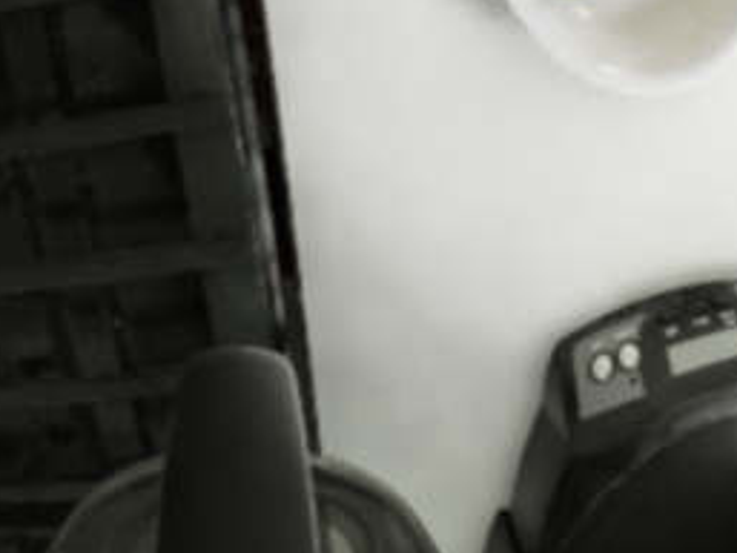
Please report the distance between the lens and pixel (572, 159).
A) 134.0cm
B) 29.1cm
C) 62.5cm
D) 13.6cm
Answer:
B)
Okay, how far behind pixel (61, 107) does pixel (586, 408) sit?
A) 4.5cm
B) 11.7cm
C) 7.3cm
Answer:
A)
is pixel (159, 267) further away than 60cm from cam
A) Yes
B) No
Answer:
B)
